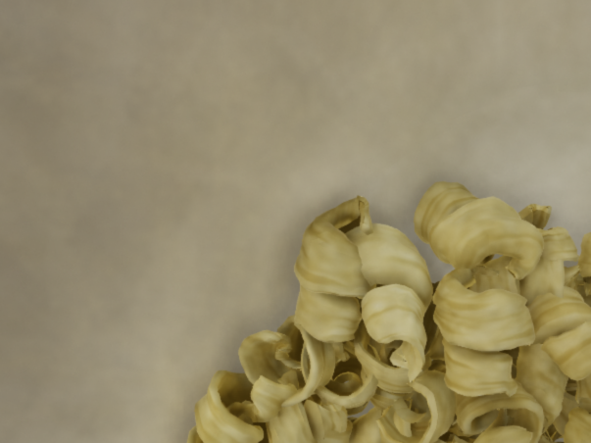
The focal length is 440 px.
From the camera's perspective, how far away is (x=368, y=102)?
8.1 cm

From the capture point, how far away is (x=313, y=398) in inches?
3.69

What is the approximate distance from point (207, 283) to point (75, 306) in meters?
0.028

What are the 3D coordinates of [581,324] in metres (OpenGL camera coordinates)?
(0.059, -0.019, -0.076)

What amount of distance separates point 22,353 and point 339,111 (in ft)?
0.228

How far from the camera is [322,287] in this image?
8.5cm

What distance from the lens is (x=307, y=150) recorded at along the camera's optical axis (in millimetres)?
83

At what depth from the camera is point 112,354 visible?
74 mm

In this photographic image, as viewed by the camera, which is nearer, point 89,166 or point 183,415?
point 89,166

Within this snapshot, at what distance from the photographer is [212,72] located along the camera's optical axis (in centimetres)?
6.1

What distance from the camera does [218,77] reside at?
0.062m

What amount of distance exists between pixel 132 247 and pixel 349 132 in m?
0.046

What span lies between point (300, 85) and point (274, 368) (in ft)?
0.209

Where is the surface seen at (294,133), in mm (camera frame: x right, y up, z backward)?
(0, 16, -79)

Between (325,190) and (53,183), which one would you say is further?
(325,190)

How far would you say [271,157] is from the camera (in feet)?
0.261

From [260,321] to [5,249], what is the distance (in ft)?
0.203

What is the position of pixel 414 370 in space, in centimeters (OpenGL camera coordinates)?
(2.3, -2.8, -7.8)

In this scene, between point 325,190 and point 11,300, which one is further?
point 325,190

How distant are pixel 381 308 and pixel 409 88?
0.140 ft

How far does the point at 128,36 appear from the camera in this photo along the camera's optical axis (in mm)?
50
